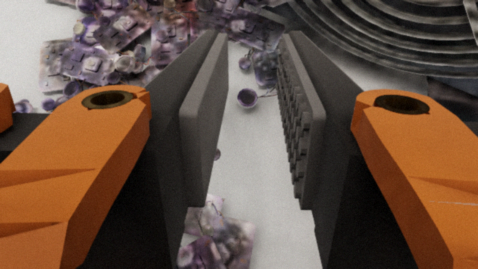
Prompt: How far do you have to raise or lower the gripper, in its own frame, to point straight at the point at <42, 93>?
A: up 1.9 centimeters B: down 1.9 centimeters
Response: B: down 1.9 centimeters

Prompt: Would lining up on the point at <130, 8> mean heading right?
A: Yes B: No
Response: B: No

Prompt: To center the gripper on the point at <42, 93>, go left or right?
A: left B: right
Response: A: left

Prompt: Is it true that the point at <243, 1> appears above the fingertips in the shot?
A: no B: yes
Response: B: yes

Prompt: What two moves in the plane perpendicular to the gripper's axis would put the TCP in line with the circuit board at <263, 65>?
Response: right 0.4 centimeters, down 0.7 centimeters

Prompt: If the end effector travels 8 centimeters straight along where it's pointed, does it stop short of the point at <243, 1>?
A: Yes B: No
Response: B: No

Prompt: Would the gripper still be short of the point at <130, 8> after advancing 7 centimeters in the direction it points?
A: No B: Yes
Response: A: No

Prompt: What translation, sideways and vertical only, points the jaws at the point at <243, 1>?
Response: left 0.5 centimeters, up 1.5 centimeters

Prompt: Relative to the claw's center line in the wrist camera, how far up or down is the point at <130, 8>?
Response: up 1.3 centimeters

